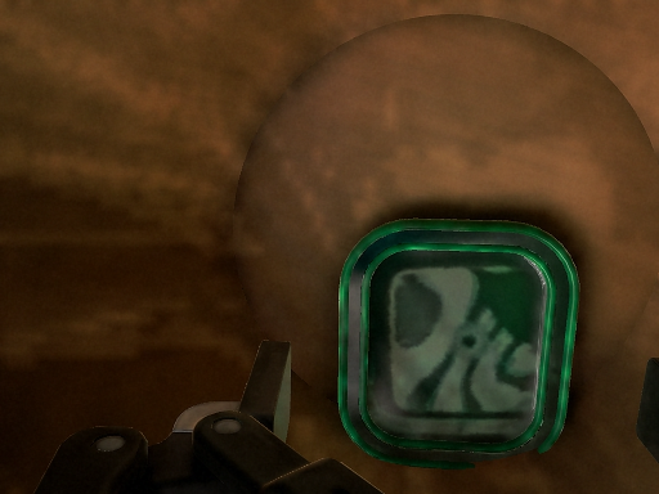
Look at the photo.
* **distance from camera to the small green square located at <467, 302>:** 21.4 centimeters.
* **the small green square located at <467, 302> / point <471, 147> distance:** 5.2 centimeters.
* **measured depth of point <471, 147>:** 20.6 centimeters.
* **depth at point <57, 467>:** 9.7 centimeters.
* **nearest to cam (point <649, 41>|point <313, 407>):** Point <649, 41>.
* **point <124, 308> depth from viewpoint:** 19.5 centimeters.
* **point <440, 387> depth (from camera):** 22.3 centimeters.
